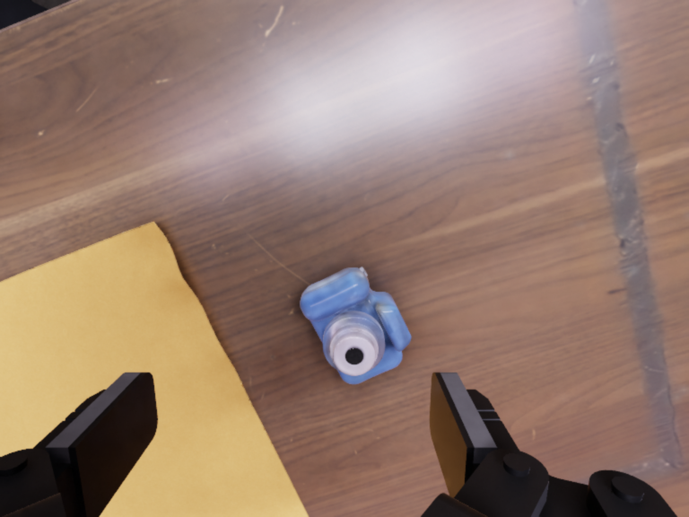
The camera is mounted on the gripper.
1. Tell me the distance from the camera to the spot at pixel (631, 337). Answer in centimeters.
About 31.5 cm.
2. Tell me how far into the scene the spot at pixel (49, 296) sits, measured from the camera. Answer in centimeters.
About 31.0 cm.
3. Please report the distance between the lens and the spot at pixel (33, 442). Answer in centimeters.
About 34.0 cm.
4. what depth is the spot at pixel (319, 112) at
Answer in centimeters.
About 28.0 cm.
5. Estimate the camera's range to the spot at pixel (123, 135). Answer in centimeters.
About 28.5 cm.
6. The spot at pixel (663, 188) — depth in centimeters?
About 28.9 cm.
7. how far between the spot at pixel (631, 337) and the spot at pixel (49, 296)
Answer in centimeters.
About 43.4 cm.
